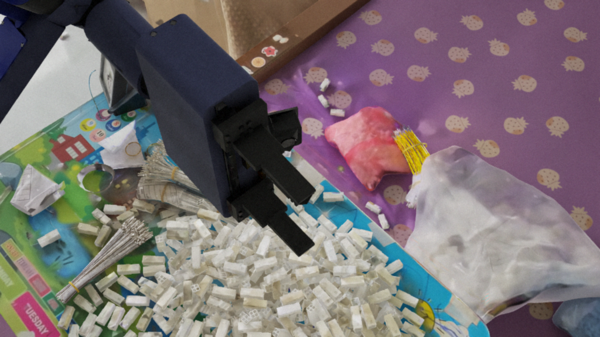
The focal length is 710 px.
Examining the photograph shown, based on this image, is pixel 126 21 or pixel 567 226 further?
pixel 567 226

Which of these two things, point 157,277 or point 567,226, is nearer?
point 157,277

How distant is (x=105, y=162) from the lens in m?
0.949

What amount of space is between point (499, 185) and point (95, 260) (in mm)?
643

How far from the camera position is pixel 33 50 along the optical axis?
596 mm

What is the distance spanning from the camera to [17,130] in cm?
193.6

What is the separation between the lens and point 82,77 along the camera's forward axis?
203.8 cm

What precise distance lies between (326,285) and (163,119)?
326 millimetres

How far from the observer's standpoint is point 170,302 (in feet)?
2.728

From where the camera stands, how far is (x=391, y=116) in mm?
1284

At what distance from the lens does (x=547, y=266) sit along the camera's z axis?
103.4 centimetres

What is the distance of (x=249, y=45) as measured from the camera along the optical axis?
172.4 cm

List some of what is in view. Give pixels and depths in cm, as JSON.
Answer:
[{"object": "paper wrapper", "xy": [34, 195], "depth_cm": 90.7}, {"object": "white connector", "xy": [61, 325], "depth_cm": 82.1}]

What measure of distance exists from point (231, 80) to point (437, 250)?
0.688 metres

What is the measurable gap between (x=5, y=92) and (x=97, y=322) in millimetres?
331

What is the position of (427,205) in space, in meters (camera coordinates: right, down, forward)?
(0.203, 0.058, 1.134)

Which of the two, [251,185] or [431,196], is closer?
[251,185]

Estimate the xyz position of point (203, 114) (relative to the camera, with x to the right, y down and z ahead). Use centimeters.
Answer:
(-6.3, -3.6, 46.9)
